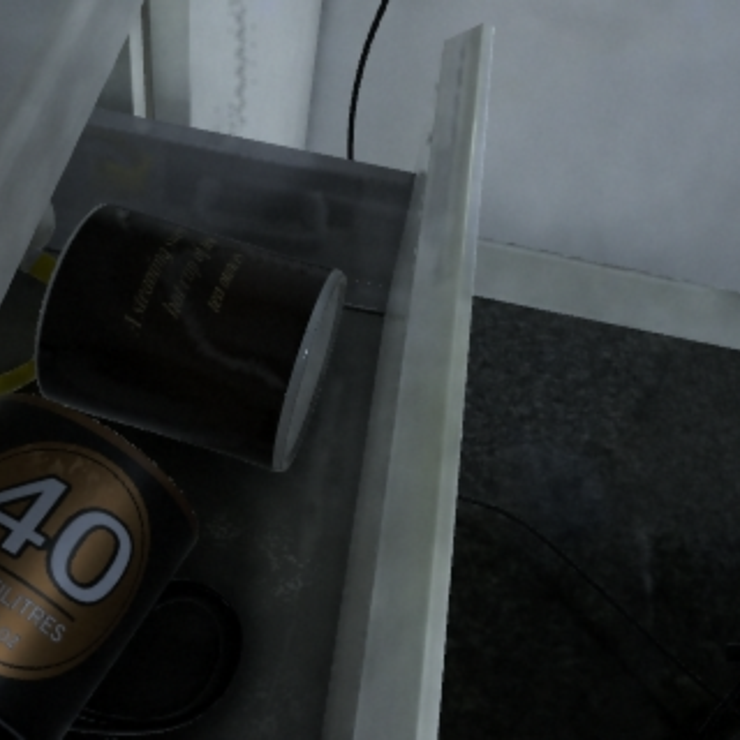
So how long's the dark brown mug near <167, 304>, in centimeters? Roughly is fine.
=> 12 cm.
gripper aperture needed for the dark brown mug near <167, 304>, in centimeters? Roughly is fine.
=> 8 cm.
